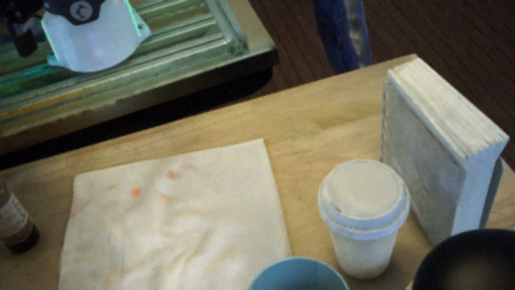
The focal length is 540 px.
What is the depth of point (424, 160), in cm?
54.9
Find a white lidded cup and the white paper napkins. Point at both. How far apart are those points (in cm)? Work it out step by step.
White lidded cup: at (364, 210), depth ≈ 50.6 cm
White paper napkins: at (427, 89), depth ≈ 53.3 cm
Gap across the image ≈ 13.6 cm
Depth gap = 53.3 − 50.6 = 2.7 cm
Distance = √(gap across the image² + depth gap²) = √(13.6² + 2.7²) = 13.9 cm
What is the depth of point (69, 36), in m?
0.89
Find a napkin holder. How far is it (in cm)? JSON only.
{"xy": [407, 142], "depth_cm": 57.6}
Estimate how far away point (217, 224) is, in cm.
65.9
